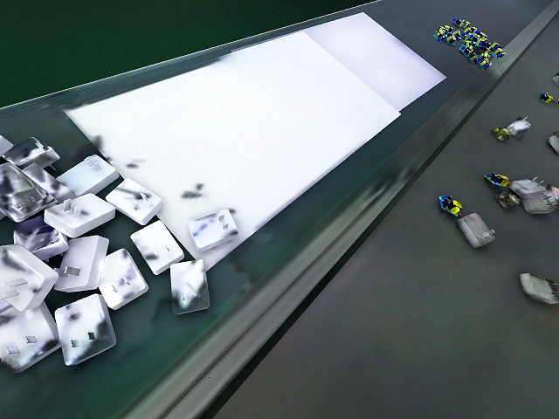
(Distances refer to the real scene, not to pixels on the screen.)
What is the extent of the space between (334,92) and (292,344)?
18.92 inches

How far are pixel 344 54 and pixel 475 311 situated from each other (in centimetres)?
59.5

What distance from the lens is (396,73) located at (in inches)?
24.76

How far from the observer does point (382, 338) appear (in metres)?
0.322

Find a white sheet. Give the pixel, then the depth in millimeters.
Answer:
[282, 109], 463 millimeters

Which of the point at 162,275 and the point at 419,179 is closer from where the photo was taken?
the point at 162,275

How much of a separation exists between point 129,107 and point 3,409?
0.365 metres

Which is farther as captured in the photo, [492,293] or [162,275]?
[492,293]

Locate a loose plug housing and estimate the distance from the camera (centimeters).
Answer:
(86,323), 23.9 centimeters

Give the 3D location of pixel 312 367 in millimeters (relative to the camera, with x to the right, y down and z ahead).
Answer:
(38, 181, 287)

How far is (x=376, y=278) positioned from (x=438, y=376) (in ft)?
0.447

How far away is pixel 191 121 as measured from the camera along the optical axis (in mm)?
397

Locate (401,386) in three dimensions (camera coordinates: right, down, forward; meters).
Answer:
(0.147, 0.213, 0.301)

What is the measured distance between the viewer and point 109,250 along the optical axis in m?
0.286

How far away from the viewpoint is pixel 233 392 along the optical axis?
258mm

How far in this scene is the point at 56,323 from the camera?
0.804 feet

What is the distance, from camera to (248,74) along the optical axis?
1.588ft

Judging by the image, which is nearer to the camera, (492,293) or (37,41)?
(492,293)

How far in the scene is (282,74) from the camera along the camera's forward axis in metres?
0.511
